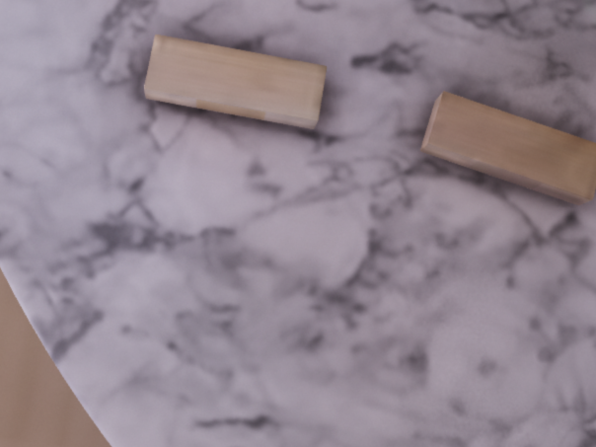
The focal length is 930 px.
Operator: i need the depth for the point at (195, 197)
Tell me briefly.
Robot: The point at (195, 197) sits 399 millimetres from the camera.
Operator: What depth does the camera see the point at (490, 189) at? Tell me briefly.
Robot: In camera coordinates, the point at (490, 189) has a depth of 414 millimetres.
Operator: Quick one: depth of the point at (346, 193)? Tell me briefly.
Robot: Relative to the camera, the point at (346, 193) sits at a depth of 407 millimetres.
